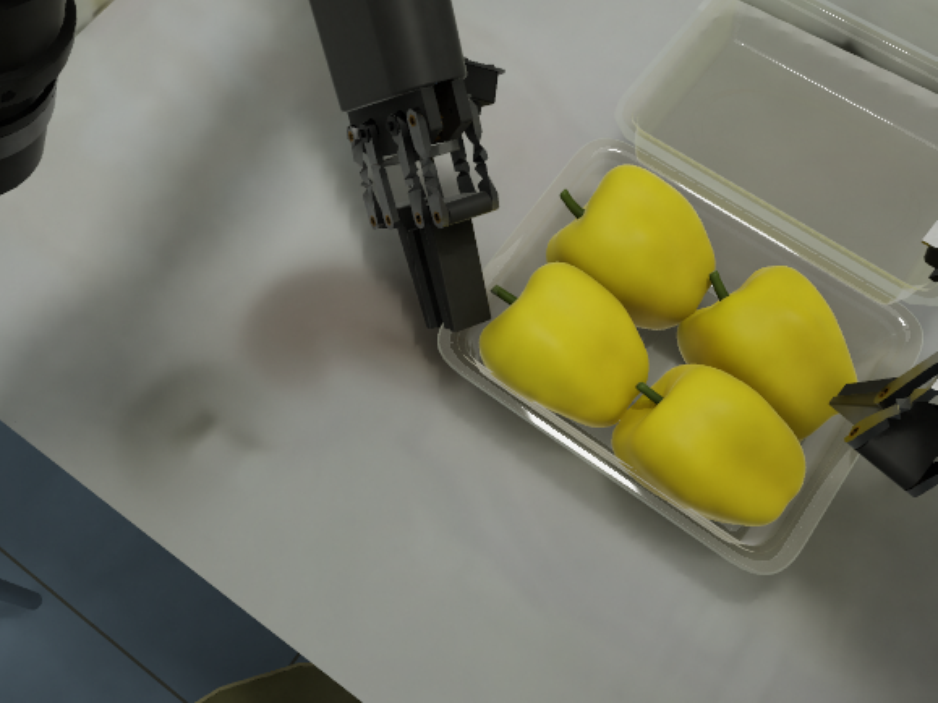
<question>In the real world, how wide is the yellow pepper near (702, 438)? Spell it out.</question>
<answer>eighty-eight millimetres</answer>
<question>depth from camera for the yellow pepper near (702, 438)
Spell it out.</question>
<answer>four hundred fifty-eight millimetres</answer>
